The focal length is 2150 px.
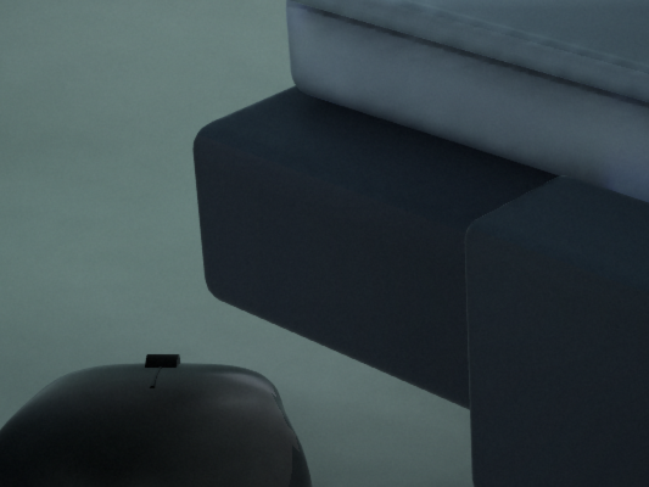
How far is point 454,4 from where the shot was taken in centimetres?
20.0

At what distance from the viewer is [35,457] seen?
14.23 inches

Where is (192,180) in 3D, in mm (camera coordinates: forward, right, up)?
(573, -35, 17)

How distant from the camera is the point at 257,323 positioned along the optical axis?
0.487 meters

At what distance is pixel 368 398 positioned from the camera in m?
0.449

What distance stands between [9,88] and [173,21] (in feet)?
0.251

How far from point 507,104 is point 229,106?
1.407ft

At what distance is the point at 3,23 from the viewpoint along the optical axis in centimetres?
71.9

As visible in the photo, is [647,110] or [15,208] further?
[15,208]

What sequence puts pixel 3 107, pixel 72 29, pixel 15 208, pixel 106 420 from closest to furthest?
pixel 106 420
pixel 15 208
pixel 3 107
pixel 72 29

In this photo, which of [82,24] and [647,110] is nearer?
[647,110]

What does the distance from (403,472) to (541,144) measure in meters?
0.226

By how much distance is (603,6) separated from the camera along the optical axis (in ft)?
0.646

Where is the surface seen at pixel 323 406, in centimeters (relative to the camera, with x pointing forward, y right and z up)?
(44.7, 0.0, -3.4)

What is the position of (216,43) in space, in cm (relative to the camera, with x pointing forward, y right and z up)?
(68.4, -3.4, 6.4)

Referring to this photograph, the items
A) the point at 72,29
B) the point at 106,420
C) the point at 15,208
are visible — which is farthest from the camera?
the point at 72,29

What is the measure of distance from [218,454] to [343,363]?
0.108 m

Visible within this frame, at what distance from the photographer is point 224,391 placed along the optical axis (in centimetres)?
38.2

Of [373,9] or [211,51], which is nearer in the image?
[373,9]

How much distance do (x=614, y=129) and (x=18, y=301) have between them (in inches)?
12.96

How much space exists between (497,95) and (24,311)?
313 mm

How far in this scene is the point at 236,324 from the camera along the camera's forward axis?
0.487m

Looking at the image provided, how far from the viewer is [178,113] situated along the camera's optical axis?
0.624 meters
